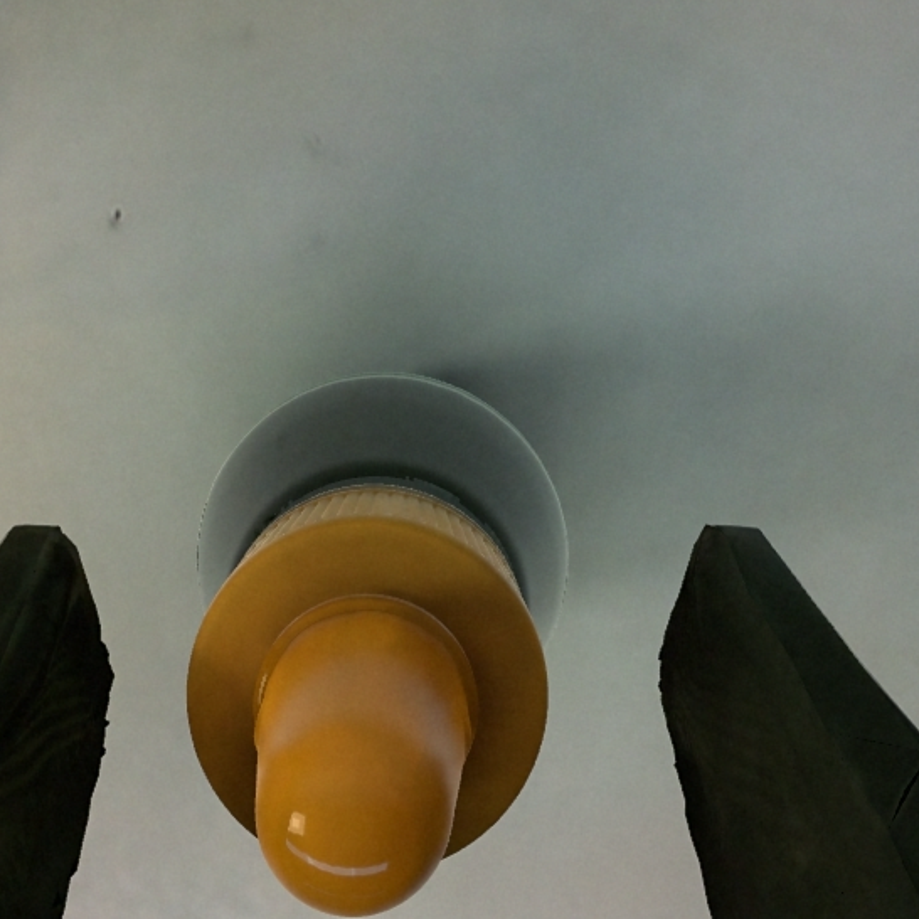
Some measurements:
the spot at x=169, y=727 distance (gripper tips): 0.16 meters
sideways move to the spot at x=160, y=275: left: 0.05 meters
the spot at x=823, y=414 left-right offset from the jaws: right: 0.10 meters
fingers to the spot at x=160, y=275 forward along the gripper's pointing direction: 0.14 meters
